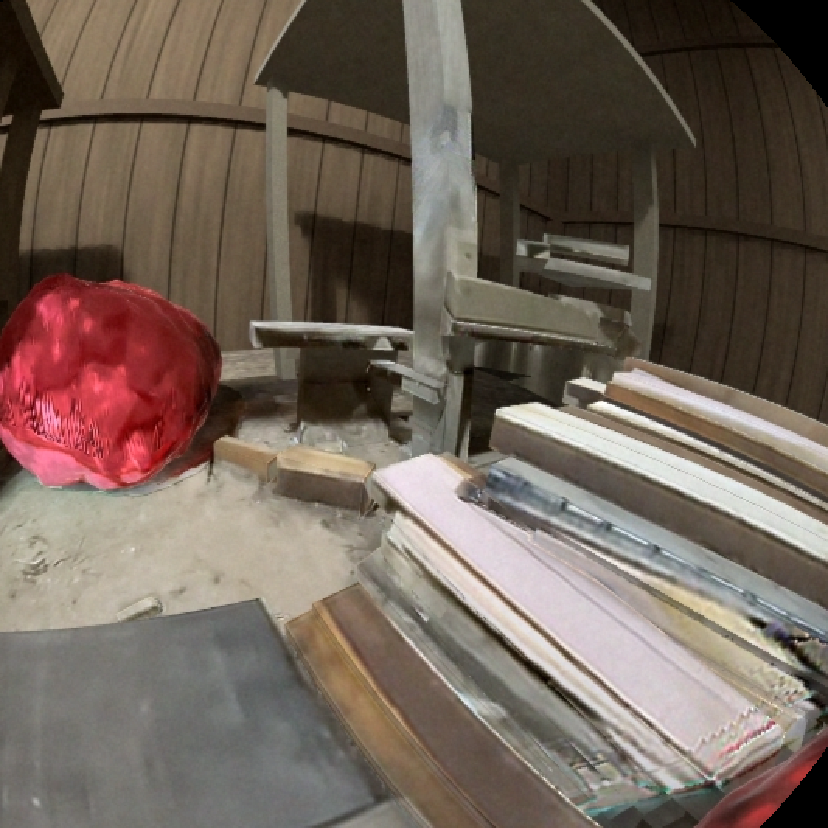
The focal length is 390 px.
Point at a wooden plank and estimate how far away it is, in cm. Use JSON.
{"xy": [648, 396], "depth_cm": 29.6}
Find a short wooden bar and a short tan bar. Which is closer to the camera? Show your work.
Short wooden bar: pixel (351, 490), depth ≈ 37.0 cm
Short tan bar: pixel (266, 463), depth ≈ 42.9 cm
Depths: 37.0 < 42.9
Closer to the camera: short wooden bar
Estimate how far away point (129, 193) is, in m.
0.94
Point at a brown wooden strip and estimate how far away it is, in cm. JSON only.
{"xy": [362, 679], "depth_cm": 14.1}
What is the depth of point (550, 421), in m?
0.25
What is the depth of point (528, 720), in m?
0.14
